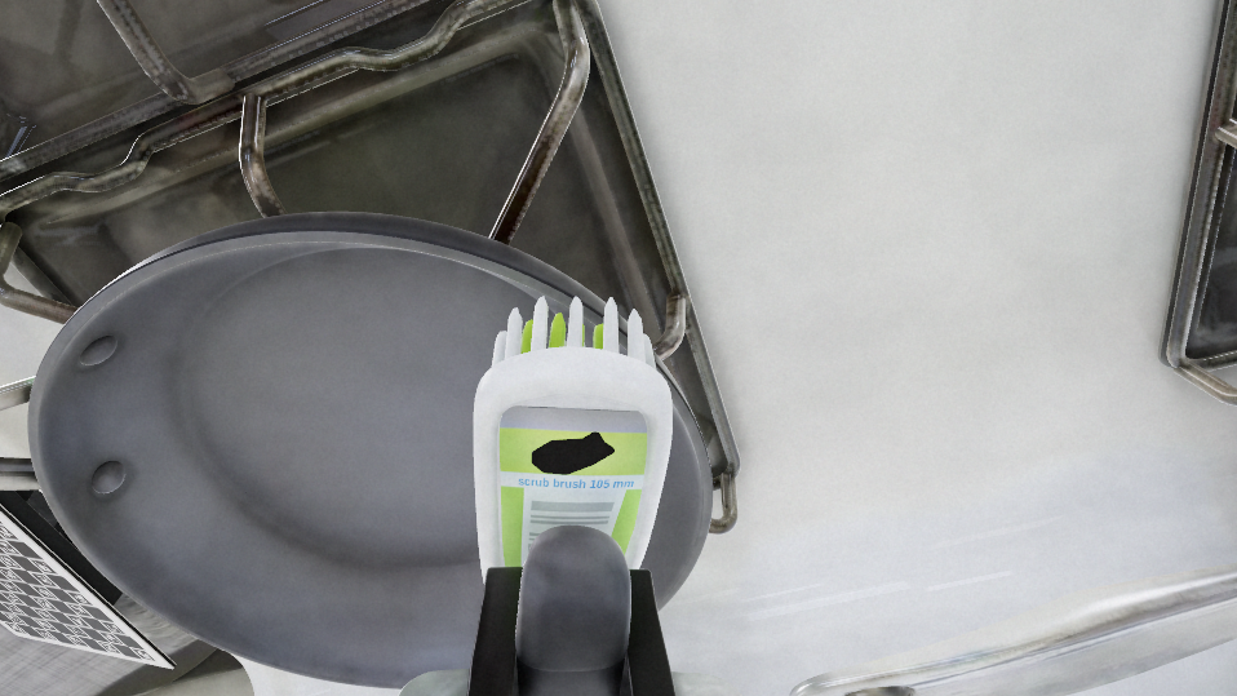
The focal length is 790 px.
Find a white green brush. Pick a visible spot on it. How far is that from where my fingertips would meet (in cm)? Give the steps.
Where the fingertips would meet: pixel (567, 609), depth: about 15.9 cm
White green brush: pixel (584, 511), depth: about 16.3 cm
Forward = object depth - fingertip depth = 16.3 - 15.9 = 0.4 cm
Right of the fingertips: about 0.4 cm
Down from the fingertips: about -1.9 cm
Total distance = sqrt(forward^2 + right^2 + down^2) = sqrt(0.4^2 + 0.4^2 + (-1.9)^2) = 2.0 cm
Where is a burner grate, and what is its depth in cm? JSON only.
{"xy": [592, 13], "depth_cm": 22.5}
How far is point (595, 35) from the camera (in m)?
0.228
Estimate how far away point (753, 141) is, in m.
0.258
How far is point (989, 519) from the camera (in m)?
0.367
